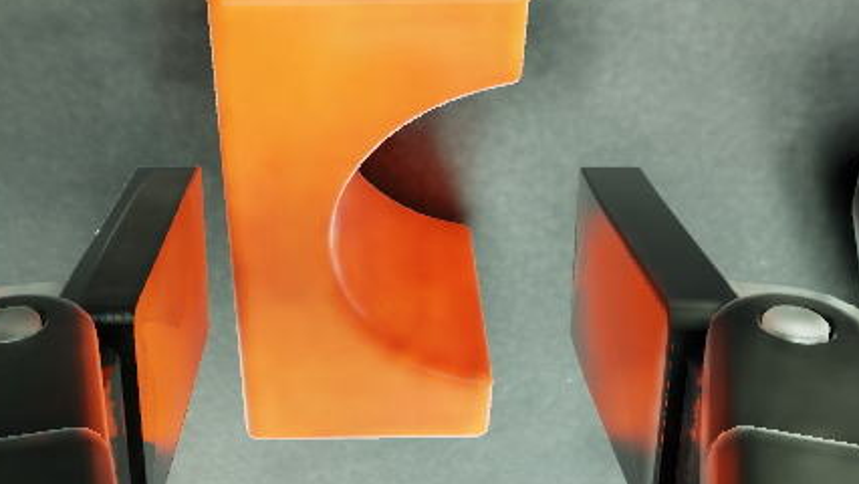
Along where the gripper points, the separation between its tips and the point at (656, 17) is 14 millimetres.
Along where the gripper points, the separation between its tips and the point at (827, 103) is 18 millimetres.
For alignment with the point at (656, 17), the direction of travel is right.
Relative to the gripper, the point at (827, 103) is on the right.
